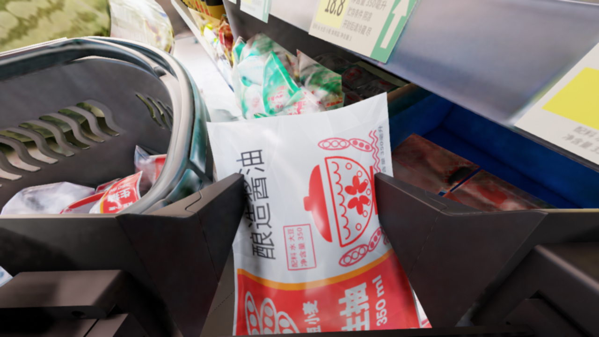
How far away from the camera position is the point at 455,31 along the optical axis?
3.85 inches

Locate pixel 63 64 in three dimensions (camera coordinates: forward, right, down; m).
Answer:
(0.240, -0.315, -0.139)

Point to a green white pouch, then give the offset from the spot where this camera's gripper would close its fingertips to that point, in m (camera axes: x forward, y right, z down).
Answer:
[314,75], offset (0.173, 0.021, -0.154)

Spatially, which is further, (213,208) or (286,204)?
(286,204)

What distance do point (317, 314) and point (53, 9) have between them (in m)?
0.658

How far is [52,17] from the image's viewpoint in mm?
344

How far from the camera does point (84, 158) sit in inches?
11.79

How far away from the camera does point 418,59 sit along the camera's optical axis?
11.3 cm

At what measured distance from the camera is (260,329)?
0.092 m

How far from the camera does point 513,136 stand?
0.351m

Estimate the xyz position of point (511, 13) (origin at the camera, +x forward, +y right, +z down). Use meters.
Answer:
(0.082, 0.097, -0.071)

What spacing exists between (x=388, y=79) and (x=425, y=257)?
69.8 centimetres

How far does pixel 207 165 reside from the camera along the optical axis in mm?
121

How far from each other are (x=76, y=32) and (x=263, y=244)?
62.3 cm

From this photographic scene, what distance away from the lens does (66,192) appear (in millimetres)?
277

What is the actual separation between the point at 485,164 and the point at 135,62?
2.064 feet

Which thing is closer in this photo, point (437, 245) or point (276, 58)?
point (437, 245)
